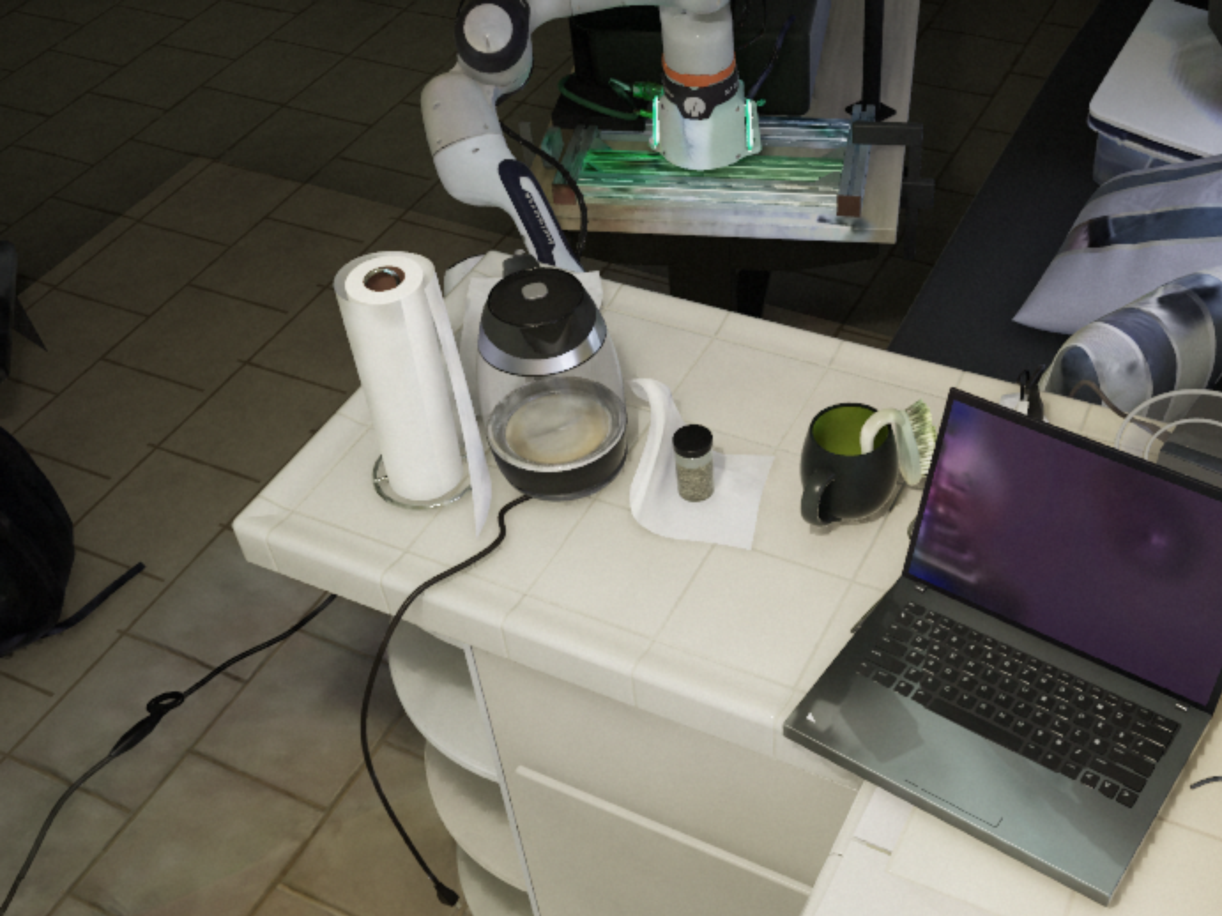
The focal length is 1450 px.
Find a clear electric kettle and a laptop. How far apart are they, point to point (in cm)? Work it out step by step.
Clear electric kettle: at (547, 395), depth: about 149.3 cm
Laptop: at (1021, 607), depth: about 141.4 cm
Gap across the image: about 51.7 cm
Depth gap = 149.3 - 141.4 = 7.9 cm
Distance = sqrt(gap across the image^2 + depth gap^2) = sqrt(51.7^2 + 7.9^2) = 52.3 cm
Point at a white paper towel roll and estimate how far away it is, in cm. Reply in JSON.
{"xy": [405, 335], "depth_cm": 146.8}
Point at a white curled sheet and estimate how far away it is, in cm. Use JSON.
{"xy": [655, 480], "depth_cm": 159.3}
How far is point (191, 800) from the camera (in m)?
2.49
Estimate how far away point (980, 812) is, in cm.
128.0
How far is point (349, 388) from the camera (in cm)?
323.3
